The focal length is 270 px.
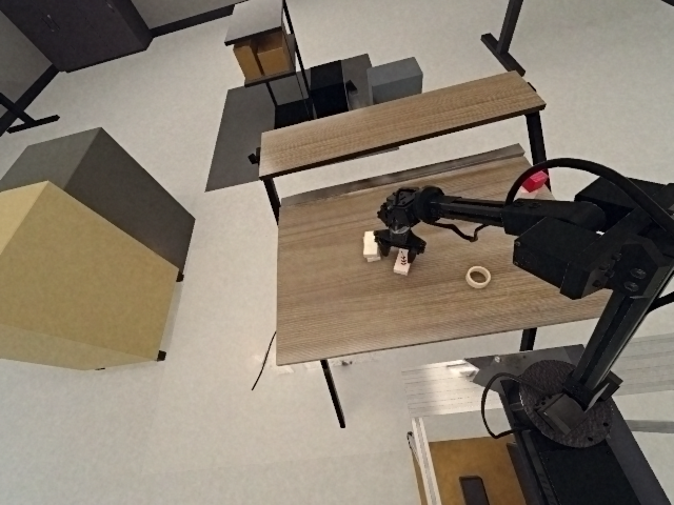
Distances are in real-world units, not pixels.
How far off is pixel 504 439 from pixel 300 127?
1080mm

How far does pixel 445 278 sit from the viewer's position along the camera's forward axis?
1.830ft

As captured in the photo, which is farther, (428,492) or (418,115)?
(418,115)

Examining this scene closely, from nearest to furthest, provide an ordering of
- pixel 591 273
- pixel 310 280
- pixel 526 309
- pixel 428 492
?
pixel 591 273 → pixel 428 492 → pixel 526 309 → pixel 310 280

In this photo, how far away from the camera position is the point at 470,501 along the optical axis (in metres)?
0.752

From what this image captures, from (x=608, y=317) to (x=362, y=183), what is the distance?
57.8 centimetres

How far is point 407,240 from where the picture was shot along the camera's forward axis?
522 millimetres

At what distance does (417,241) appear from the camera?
0.517 m

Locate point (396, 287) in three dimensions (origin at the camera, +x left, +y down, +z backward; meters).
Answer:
(-0.123, 0.073, -0.568)

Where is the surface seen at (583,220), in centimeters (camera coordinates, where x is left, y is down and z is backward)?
(-18.0, -2.3, -20.0)

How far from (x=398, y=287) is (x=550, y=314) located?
267mm

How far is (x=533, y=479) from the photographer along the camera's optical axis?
38.4cm

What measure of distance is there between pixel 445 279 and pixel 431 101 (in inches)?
16.61

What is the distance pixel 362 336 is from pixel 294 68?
64.45 inches

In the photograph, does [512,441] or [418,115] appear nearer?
[418,115]

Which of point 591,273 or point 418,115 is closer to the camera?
point 591,273

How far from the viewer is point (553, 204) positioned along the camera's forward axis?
0.738 ft

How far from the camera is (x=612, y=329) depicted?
9.18 inches

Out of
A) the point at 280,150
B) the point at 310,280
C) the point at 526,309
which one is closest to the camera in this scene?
the point at 526,309

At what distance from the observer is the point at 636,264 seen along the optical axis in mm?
179

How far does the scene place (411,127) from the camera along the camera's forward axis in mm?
613

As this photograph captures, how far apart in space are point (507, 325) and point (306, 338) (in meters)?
0.372

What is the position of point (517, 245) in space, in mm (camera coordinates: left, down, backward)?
(-137, -5, -207)
